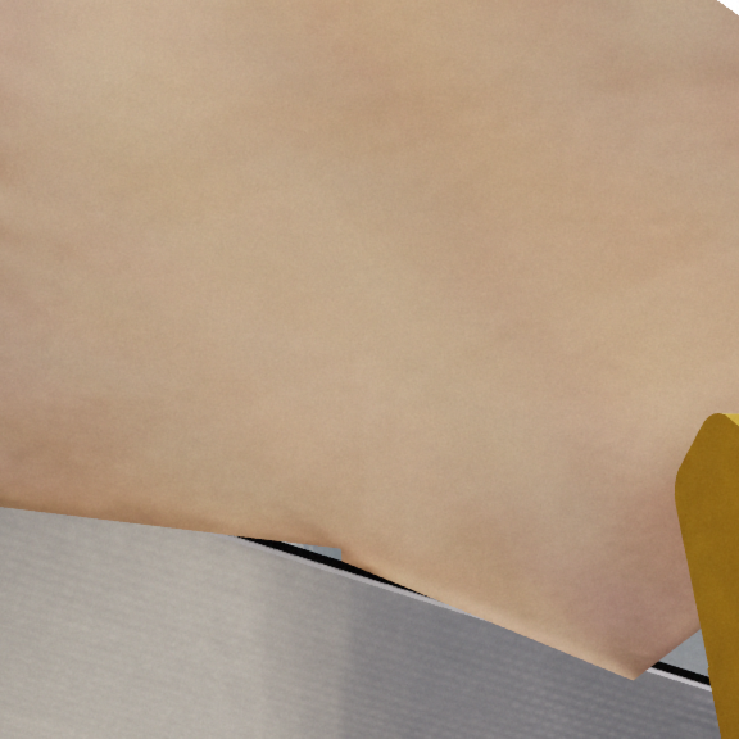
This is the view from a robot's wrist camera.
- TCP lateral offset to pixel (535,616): right: 47 millimeters
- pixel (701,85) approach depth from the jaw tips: 40 millimeters
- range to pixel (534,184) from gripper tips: 52 millimeters
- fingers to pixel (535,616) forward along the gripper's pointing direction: 21 millimeters
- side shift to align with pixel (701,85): right: 51 millimeters
